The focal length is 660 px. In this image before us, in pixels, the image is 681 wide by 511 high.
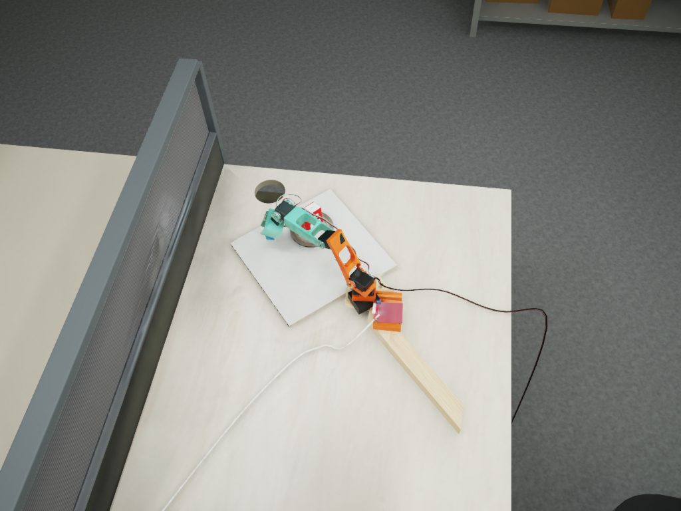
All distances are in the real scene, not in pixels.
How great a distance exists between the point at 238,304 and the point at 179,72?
20.87 inches

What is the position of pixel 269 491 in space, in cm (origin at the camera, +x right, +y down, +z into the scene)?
(-13.6, 45.2, 125.5)

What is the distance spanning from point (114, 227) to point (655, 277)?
193.0 cm

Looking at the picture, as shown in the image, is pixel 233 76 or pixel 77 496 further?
pixel 233 76

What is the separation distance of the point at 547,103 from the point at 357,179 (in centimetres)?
153.6

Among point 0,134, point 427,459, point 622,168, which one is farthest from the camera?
point 0,134

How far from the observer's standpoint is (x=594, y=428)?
2047 mm

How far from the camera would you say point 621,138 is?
2742 millimetres

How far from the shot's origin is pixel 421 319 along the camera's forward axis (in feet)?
4.781

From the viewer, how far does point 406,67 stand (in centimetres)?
303.7

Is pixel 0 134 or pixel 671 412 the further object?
pixel 0 134

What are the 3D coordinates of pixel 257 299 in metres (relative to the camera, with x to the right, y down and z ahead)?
(-0.189, 0.101, 1.499)

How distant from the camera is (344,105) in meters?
2.906

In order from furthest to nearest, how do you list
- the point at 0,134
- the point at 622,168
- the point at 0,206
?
the point at 0,134 > the point at 622,168 > the point at 0,206

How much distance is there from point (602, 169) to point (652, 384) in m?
0.931

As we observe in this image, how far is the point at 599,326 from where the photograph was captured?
2247 mm

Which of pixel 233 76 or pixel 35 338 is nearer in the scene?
pixel 35 338

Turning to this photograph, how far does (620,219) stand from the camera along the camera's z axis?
2.501 metres

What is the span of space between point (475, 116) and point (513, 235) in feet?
2.116

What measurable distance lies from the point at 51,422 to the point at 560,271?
1864 millimetres

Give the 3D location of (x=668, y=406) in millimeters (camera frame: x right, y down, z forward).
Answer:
(1039, 480, 2078)

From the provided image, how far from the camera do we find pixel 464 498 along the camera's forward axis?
4.056ft

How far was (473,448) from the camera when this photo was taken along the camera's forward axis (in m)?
1.290
